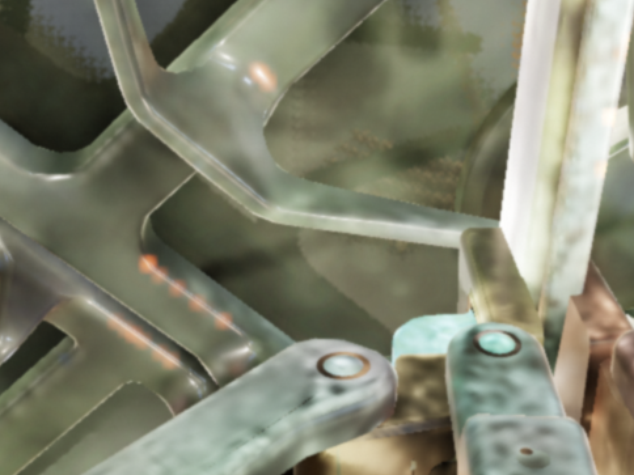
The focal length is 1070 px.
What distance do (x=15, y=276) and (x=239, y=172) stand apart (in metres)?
0.074

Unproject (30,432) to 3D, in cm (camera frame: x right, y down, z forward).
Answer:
(-8.1, 5.5, 30.8)

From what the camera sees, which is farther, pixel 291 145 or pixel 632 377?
pixel 291 145

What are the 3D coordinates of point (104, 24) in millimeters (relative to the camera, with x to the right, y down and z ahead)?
(-41, -41, 204)

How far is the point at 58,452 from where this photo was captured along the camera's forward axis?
0.351 meters

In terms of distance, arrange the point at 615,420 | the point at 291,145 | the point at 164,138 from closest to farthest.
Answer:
the point at 615,420 < the point at 164,138 < the point at 291,145

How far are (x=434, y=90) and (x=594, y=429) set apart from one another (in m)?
0.152

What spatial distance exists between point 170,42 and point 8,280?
0.071 metres

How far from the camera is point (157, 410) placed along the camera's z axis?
1.114 feet

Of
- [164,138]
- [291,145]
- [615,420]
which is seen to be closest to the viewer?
[615,420]

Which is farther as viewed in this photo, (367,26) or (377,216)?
(367,26)

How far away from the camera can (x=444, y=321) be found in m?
0.142

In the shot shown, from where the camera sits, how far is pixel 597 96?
0.127 m

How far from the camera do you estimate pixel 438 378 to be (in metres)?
0.129

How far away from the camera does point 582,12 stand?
12.4cm

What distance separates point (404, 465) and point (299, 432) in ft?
0.054

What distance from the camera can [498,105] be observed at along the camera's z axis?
0.275 metres

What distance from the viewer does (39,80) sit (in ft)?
0.899

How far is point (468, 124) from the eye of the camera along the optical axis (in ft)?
0.918

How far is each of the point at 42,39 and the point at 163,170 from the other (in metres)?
0.047

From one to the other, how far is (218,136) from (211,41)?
0.088ft

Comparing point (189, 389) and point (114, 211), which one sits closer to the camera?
point (114, 211)

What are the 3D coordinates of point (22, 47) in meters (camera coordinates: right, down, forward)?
(-0.074, -0.048, 0.269)
